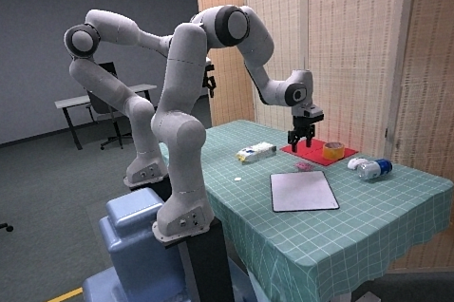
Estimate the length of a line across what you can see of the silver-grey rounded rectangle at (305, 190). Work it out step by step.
Actual span ≈ 22.4 cm
Opposite edges: (271, 193), (331, 189)
Apparent span = sqrt((331 - 271)^2 + (193 - 189)^2) = 60 px
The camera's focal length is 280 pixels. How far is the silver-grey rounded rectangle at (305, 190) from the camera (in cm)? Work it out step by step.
Depth = focal length * actual span / apparent span = 280 * 22.4 / 60 = 104.5 cm
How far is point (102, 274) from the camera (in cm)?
146.3
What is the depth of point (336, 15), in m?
1.24
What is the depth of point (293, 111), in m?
1.17
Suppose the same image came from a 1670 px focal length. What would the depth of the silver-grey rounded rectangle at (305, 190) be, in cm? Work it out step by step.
Depth = focal length * actual span / apparent span = 1670 * 22.4 / 60 = 623.5 cm
